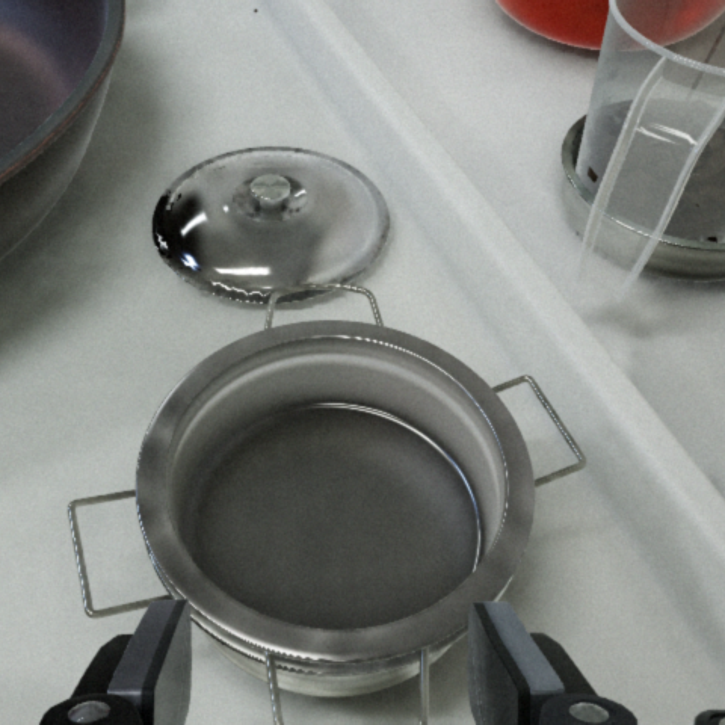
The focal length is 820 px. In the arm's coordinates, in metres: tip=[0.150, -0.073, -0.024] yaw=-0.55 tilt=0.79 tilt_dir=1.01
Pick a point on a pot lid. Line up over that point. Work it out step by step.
Pot lid: pixel (256, 245)
Going straight down, the gripper lands: below the image
Offset right in the image ≈ -0.021 m
Offset up in the image ≈ 0.165 m
Image right, in the arm's axes = (cos(yaw), sin(yaw)) = (cos(-0.55), sin(-0.55)) = (0.853, -0.523)
Image up, in the arm's axes = (-sin(yaw), cos(yaw)) = (0.523, 0.853)
Move = offset right * image right + offset up * image up = -0.021 * (0.853, -0.523) + 0.165 * (0.523, 0.853) = (0.068, 0.152) m
Goal = tip + move = (0.150, -0.073) + (0.068, 0.152) = (0.218, 0.079) m
Distance to move = sqrt(0.068^2 + 0.152^2) = 0.167 m
Already lined up (within 0.02 m)? 0.167 >= 0.02, so no
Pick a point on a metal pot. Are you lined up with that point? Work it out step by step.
Metal pot: pixel (394, 450)
Going straight down, the gripper lands: below the image
Offset right in the image ≈ 0.022 m
Offset up in the image ≈ 0.075 m
Image right, in the arm's axes = (cos(yaw), sin(yaw)) = (cos(-0.55), sin(-0.55)) = (0.853, -0.523)
Image up, in the arm's axes = (-sin(yaw), cos(yaw)) = (0.523, 0.853)
Move = offset right * image right + offset up * image up = 0.022 * (0.853, -0.523) + 0.075 * (0.523, 0.853) = (0.058, 0.052) m
Goal = tip + move = (0.150, -0.073) + (0.058, 0.052) = (0.208, -0.021) m
Distance to move = sqrt(0.058^2 + 0.052^2) = 0.078 m
Lined up (within 0.02 m)? 0.078 >= 0.02, so no
